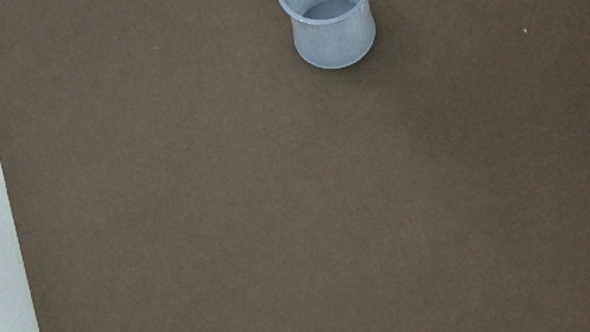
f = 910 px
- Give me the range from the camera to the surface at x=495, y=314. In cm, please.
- Estimated at 81.0 centimeters.
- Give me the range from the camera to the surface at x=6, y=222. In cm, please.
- Estimated at 92.2 centimeters.
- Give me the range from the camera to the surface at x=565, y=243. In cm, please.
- Estimated at 82.5 centimeters.
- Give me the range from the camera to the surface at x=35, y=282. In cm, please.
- Estimated at 89.0 centimeters.
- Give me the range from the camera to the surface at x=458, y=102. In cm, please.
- Estimated at 89.4 centimeters.
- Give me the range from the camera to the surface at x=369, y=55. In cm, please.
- Estimated at 93.0 centimeters.
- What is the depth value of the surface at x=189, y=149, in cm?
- Close to 92.0 centimeters.
